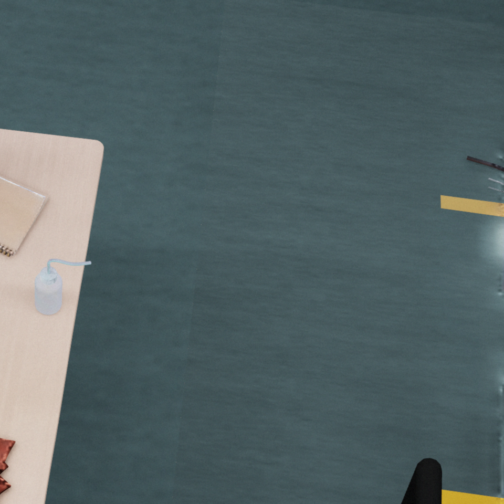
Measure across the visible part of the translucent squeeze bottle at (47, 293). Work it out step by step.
Actual span ≈ 5.1 cm
Endpoints: (34, 293), (61, 293)
Apparent span = 61 - 34 = 27 px
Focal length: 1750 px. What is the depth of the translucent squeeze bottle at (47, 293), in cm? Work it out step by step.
Distance from the camera = focal length * actual span / apparent span = 1750 * 5.1 / 27 = 330.6 cm
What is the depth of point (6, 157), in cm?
351.0
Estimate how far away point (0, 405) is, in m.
3.200
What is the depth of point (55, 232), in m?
3.417
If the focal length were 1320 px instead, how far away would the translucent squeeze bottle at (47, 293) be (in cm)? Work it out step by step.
Distance from the camera = focal length * actual span / apparent span = 1320 * 5.1 / 27 = 249.3 cm
